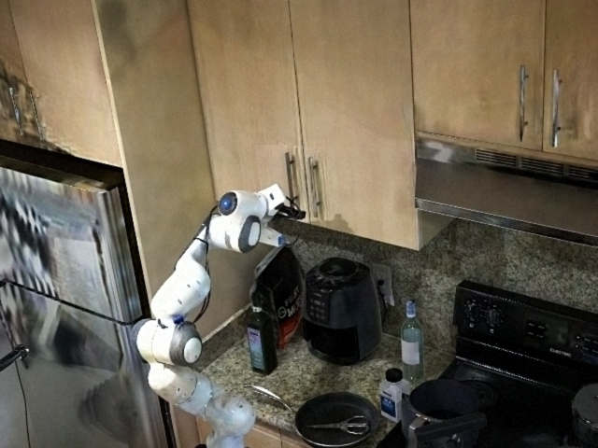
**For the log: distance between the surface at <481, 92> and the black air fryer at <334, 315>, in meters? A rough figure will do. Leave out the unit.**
1.1

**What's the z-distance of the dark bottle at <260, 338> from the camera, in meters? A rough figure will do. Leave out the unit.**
3.4

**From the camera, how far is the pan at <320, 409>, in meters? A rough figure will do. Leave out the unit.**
3.2

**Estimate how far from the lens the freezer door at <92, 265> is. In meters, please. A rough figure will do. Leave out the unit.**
3.2

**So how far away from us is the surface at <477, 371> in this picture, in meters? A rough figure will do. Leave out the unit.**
3.3

